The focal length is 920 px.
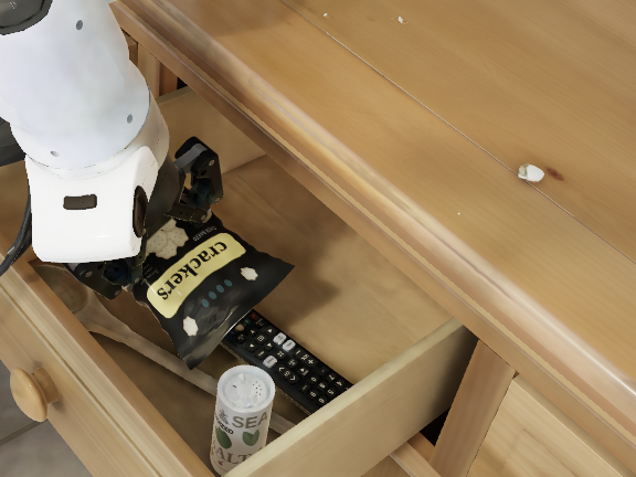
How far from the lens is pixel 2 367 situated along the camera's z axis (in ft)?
4.857

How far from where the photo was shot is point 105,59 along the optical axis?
510 mm

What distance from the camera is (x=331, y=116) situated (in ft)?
2.041

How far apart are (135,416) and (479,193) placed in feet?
0.848

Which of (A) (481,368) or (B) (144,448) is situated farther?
(A) (481,368)

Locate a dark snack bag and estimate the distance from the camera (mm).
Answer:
[187,295], 731 mm

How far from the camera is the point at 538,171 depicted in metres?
0.605

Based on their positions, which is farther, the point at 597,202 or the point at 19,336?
the point at 19,336

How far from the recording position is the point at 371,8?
73.4 centimetres

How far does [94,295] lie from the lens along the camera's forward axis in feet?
2.583

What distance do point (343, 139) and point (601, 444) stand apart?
0.860 ft

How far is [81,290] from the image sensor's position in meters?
0.792

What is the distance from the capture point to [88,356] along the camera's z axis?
1.962 feet

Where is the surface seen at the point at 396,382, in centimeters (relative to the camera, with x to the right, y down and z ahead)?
(5.6, 10.3, 65.5)

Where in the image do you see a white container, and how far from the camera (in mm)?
(250,394), 647 mm

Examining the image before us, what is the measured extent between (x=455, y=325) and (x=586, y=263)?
0.482 ft

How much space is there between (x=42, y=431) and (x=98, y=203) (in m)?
0.939

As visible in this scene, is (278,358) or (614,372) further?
(278,358)

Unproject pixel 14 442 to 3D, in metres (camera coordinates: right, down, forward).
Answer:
(-0.453, 0.305, 1.389)
